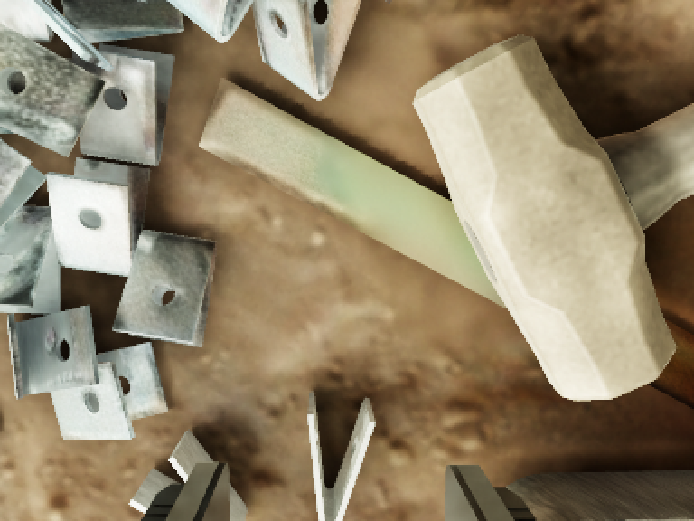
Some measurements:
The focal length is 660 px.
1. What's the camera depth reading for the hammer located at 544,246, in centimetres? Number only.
20.7
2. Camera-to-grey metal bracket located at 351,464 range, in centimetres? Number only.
24.2
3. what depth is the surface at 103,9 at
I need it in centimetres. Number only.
22.3
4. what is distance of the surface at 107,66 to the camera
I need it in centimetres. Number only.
21.4
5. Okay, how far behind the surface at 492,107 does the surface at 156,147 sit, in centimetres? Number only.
3.8
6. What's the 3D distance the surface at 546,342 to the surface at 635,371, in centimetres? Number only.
2.8
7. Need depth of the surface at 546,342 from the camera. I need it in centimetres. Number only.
22.2
